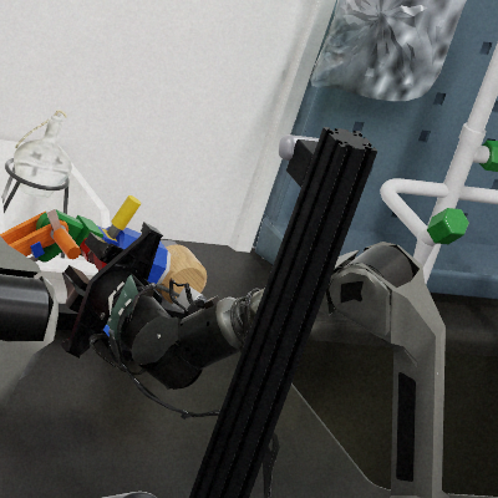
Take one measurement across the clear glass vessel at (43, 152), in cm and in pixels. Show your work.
Actual span ≈ 6.0 cm
Edges: (13, 159), (63, 149)
Span in the image = √((63 - 13)² + (159 - 149)²) = 51 px
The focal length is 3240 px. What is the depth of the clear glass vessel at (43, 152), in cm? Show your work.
Depth = focal length × actual span / span in the image = 3240 × 6.0 / 51 = 381.2 cm
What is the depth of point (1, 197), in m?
3.95
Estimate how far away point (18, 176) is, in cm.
386.0
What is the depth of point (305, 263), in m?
3.00
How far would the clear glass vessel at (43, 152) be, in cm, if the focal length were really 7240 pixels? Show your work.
Depth = focal length × actual span / span in the image = 7240 × 6.0 / 51 = 851.8 cm
